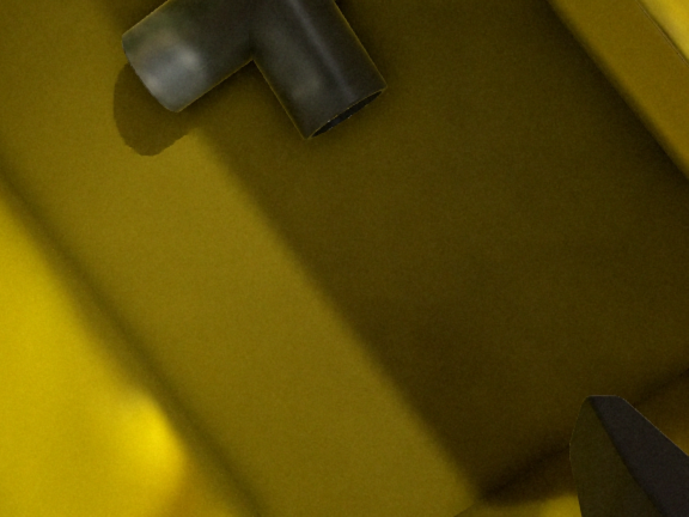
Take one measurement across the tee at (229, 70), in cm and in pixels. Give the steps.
Actual size ~ 5.2 cm
Opposite edges: (133, 70), (377, 70)
Apparent size = 377 - 133 = 244 px
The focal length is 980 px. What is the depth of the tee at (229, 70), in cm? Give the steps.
Distance = focal length * actual size / apparent size = 980 * 5.2 / 244 = 20.9 cm
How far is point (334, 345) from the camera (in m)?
0.231
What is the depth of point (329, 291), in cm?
23.0
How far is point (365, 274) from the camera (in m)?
0.227
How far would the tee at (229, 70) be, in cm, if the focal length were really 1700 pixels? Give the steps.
Distance = focal length * actual size / apparent size = 1700 * 5.2 / 244 = 36.2 cm
